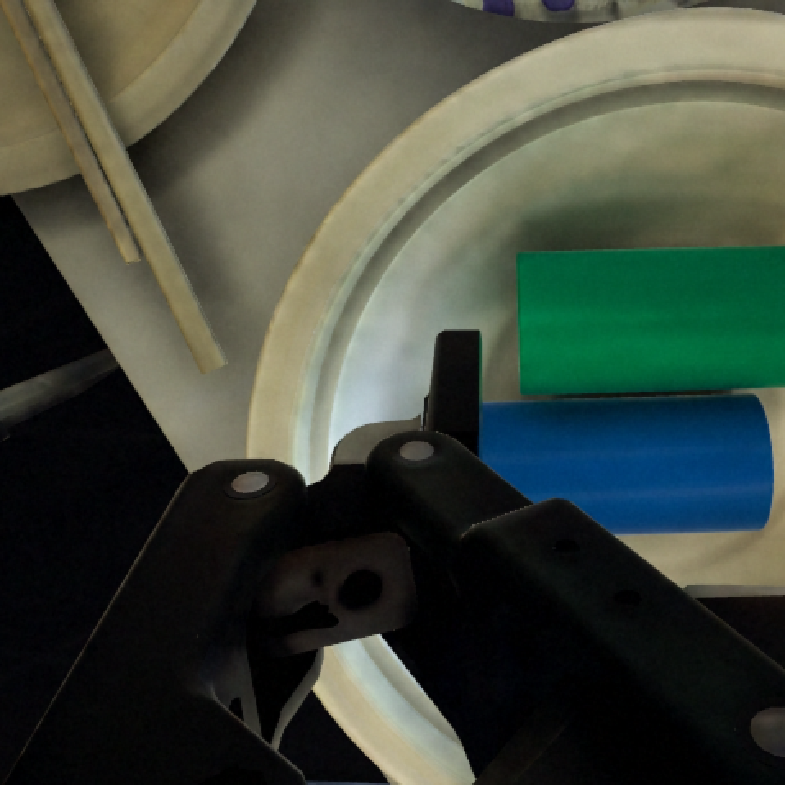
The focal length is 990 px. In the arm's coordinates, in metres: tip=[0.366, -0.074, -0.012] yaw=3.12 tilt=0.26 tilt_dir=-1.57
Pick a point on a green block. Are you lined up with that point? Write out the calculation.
Green block: at (603, 302)
Where the gripper would land: (675, 339)
Error right in the picture ≈ -0.014 m
Error up in the picture ≈ 0.008 m
Picture right, in the arm's axes = (cos(yaw), sin(yaw)) = (cos(3.12), sin(3.12)) = (-1.000, 0.022)
Picture up, in the arm's axes = (-sin(yaw), cos(yaw)) = (-0.022, -1.000)
Move = error right * picture right + error up * picture up = -0.014 * (-1.000, 0.022) + 0.008 * (-0.022, -1.000) = (0.014, -0.008) m
New position = tip + move = (0.366, -0.074) + (0.014, -0.008) = (0.380, -0.082) m
Length of the move = sqrt(0.014^2 + (-0.008)^2) = 0.016 m
Lined up (within 0.02 m)? 0.016 < 0.02, so yes
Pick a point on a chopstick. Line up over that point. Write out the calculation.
Chopstick: at (172, 287)
Where the gripper would land: (675, 339)
Error right in the picture ≈ -0.100 m
Error up in the picture ≈ 0.009 m
Picture right, in the arm's axes = (cos(yaw), sin(yaw)) = (cos(3.12), sin(3.12)) = (-1.000, 0.022)
Picture up, in the arm's axes = (-sin(yaw), cos(yaw)) = (-0.022, -1.000)
Move = error right * picture right + error up * picture up = -0.100 * (-1.000, 0.022) + 0.009 * (-0.022, -1.000) = (0.100, -0.011) m
New position = tip + move = (0.366, -0.074) + (0.100, -0.011) = (0.466, -0.085) m
Length of the move = sqrt(0.100^2 + (-0.011)^2) = 0.101 m
Lined up before moving (within 0.02 m)? 0.101 >= 0.02, so no
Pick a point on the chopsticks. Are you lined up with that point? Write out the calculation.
Chopsticks: at (84, 164)
Where the gripper would land: (675, 339)
Error right in the picture ≈ -0.115 m
Error up in the picture ≈ 0.033 m
Picture right, in the arm's axes = (cos(yaw), sin(yaw)) = (cos(3.12), sin(3.12)) = (-1.000, 0.022)
Picture up, in the arm's axes = (-sin(yaw), cos(yaw)) = (-0.022, -1.000)
Move = error right * picture right + error up * picture up = -0.115 * (-1.000, 0.022) + 0.033 * (-0.022, -1.000) = (0.114, -0.036) m
New position = tip + move = (0.366, -0.074) + (0.114, -0.036) = (0.480, -0.110) m
Length of the move = sqrt(0.114^2 + (-0.036)^2) = 0.120 m
Lined up (within 0.02 m)? 0.120 >= 0.02, so no
